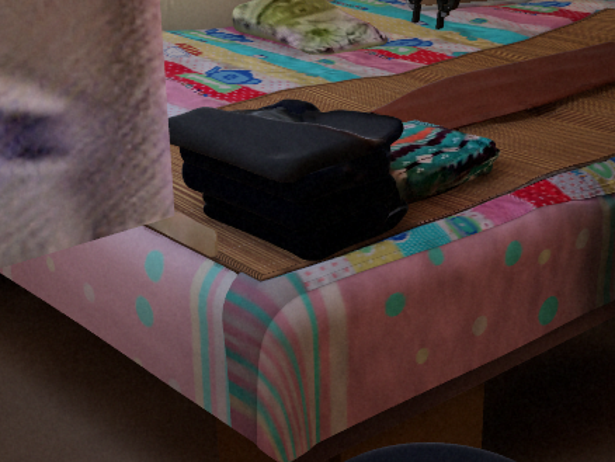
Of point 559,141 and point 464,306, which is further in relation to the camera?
point 559,141

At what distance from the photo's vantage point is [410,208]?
1.939 m

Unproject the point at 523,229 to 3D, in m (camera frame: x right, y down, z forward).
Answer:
(0.358, -0.002, 1.917)

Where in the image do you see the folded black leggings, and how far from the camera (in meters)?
(326, 216), 1.724 meters

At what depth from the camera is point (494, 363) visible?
1981 millimetres

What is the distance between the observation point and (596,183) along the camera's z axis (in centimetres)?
207.4

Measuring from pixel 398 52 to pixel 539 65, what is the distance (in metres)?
0.419

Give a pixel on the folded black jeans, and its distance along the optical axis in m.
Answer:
(337,240), 1.744 m

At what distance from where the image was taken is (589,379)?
249.4 cm

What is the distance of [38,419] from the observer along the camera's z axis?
239.2 cm

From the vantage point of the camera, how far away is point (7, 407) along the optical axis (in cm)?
243.6

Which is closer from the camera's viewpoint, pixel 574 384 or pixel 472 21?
pixel 574 384

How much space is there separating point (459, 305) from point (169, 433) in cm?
75.9

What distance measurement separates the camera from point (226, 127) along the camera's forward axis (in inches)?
70.25

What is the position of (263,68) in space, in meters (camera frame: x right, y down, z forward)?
(-0.106, -0.392, 2.789)

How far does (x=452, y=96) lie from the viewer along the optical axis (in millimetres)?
2486

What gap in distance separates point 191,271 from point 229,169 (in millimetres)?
169

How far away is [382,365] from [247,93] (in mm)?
982

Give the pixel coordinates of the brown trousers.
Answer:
[454, 113]

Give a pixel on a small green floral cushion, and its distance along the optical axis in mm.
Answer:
(325, 35), 3064 mm

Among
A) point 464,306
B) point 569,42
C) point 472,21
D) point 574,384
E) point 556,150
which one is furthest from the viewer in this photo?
point 472,21

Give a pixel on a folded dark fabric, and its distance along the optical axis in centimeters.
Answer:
[287,148], 171.6 centimeters
